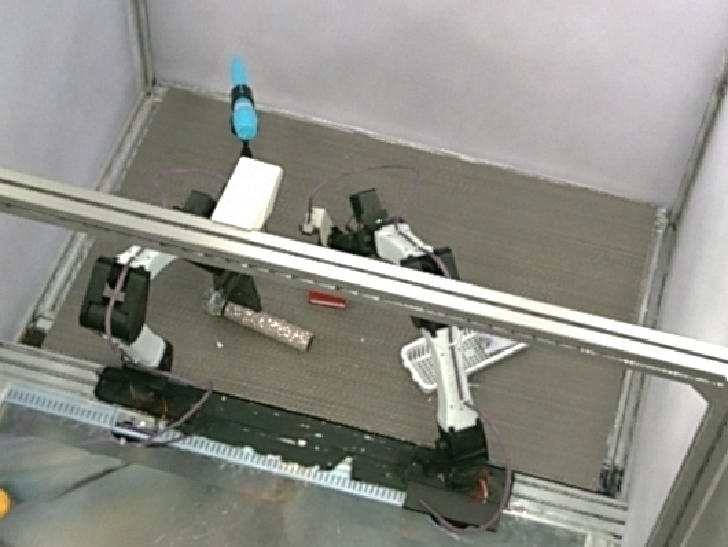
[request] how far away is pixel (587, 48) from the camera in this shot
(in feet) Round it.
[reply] 9
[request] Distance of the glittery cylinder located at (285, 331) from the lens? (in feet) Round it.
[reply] 9
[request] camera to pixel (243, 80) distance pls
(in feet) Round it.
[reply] 10
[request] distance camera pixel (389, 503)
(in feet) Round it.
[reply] 9
